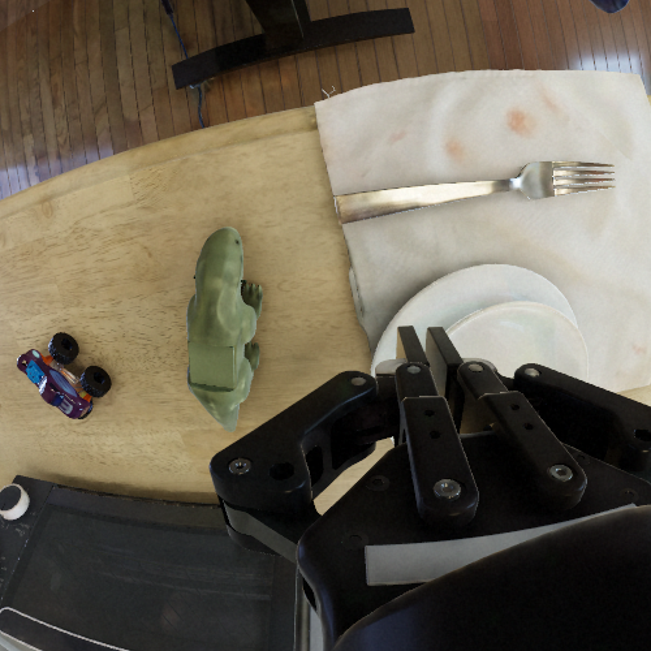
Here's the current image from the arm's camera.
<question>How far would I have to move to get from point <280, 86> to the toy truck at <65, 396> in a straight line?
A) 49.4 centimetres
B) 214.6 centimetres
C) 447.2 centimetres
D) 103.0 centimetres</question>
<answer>D) 103.0 centimetres</answer>
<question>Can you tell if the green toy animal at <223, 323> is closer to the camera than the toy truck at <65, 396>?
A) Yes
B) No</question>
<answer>A) Yes</answer>
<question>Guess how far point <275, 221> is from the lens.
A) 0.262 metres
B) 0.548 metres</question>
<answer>A) 0.262 metres</answer>
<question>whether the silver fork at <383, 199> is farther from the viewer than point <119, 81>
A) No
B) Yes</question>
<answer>A) No</answer>
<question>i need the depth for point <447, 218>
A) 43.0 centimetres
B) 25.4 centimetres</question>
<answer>B) 25.4 centimetres</answer>
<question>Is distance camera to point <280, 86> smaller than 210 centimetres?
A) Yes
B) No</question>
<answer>A) Yes</answer>
